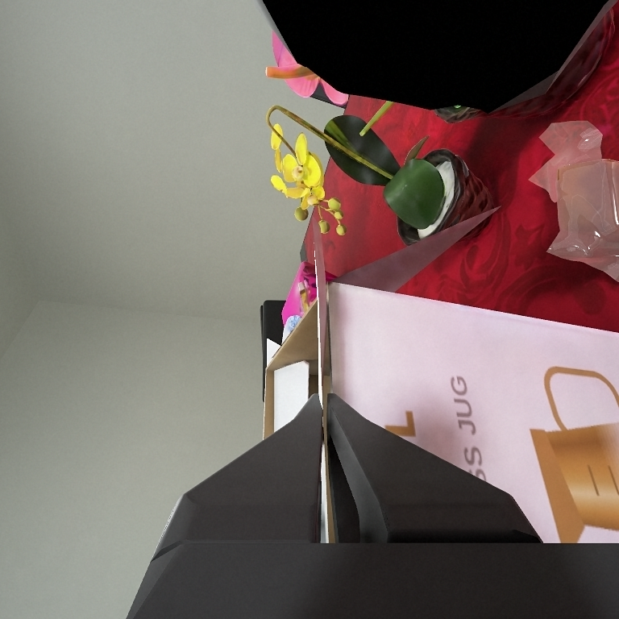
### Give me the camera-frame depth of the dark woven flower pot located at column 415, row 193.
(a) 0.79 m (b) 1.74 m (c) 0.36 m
(c)

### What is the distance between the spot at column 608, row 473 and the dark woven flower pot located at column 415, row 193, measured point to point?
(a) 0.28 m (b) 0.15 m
(a)

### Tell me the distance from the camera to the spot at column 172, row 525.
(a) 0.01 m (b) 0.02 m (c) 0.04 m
(c)

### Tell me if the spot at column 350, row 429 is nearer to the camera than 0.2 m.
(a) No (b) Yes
(b)

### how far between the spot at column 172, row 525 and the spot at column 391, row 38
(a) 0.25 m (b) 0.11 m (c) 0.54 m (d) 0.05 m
(d)

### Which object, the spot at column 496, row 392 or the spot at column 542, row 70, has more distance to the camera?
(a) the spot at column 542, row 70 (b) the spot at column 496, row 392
(b)

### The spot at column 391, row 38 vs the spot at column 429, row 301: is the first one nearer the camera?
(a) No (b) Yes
(b)

